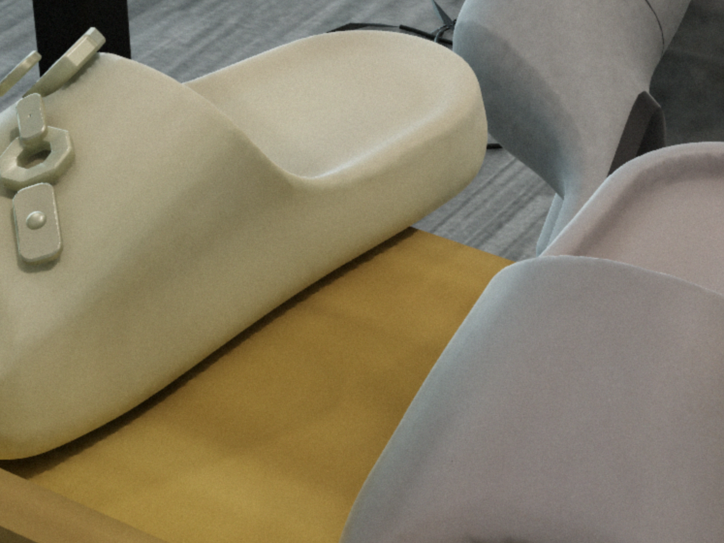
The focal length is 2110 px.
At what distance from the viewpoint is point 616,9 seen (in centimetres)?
112.2

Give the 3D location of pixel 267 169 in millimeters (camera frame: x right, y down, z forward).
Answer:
(-27, -29, 605)

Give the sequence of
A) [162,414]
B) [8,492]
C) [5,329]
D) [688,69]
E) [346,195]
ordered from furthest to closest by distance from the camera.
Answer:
1. [688,69]
2. [346,195]
3. [162,414]
4. [5,329]
5. [8,492]

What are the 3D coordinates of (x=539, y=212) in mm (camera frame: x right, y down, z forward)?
(192, -63, 2278)

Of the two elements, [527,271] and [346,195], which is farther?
[346,195]

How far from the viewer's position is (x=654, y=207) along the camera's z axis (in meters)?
0.640

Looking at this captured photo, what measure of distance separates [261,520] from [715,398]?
0.132 metres

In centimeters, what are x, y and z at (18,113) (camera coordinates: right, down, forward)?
(-9.6, -4.4, 59.1)

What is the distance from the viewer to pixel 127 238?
573mm

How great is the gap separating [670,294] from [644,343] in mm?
15

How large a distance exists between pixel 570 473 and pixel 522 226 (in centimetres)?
177.7

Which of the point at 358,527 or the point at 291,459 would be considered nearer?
the point at 358,527

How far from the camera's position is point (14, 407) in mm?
559

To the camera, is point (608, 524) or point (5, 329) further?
point (5, 329)

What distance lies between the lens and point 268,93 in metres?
0.690

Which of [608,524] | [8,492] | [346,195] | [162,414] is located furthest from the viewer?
[346,195]

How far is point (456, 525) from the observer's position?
49.1cm

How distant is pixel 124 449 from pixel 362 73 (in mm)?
178

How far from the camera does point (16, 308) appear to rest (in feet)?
1.837

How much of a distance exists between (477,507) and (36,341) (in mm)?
138

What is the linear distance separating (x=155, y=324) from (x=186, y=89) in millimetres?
66

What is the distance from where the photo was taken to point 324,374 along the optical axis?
1.999 feet

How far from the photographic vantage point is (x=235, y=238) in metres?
0.605
